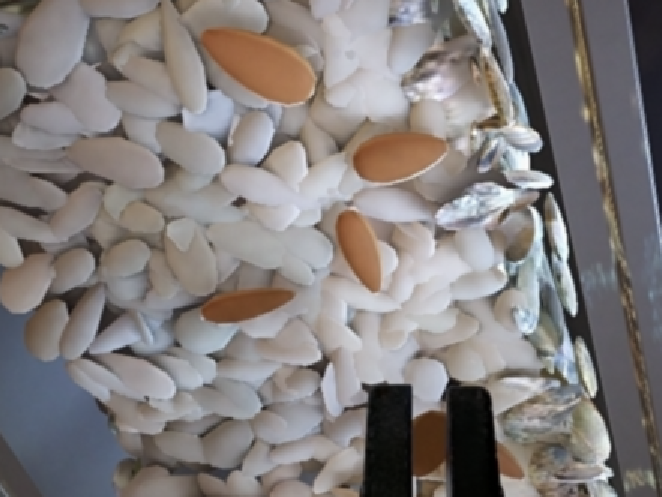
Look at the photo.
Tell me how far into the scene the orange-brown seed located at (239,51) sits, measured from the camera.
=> 13.6 centimeters.
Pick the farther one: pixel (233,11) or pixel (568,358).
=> Pixel (568,358).
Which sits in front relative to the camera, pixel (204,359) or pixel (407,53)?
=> Pixel (407,53).
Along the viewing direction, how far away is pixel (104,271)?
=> 17.6 centimeters.
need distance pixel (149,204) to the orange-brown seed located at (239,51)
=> 3.9 centimeters.
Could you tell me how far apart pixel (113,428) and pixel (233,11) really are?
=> 10.8 centimeters.
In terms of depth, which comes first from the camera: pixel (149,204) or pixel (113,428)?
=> Pixel (149,204).
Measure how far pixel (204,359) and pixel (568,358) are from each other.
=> 7.7 centimeters.
